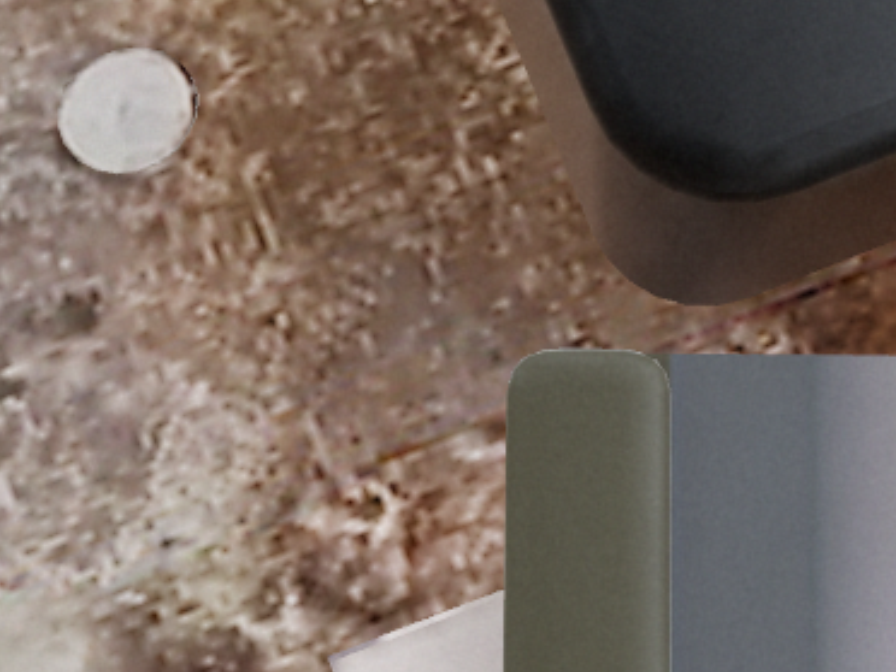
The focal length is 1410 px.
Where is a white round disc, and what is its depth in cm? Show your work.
Location: (140, 107)
Edges: (58, 110), (197, 110)
Span in pixels = 197 - 58 = 139 px
True span ≈ 9.3 cm
Depth = focal length · true span / span in pixels = 1410 · 9.3 / 139 = 94.3 cm
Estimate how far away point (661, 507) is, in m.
0.167
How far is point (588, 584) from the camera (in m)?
0.165
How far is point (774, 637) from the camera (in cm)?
16.9
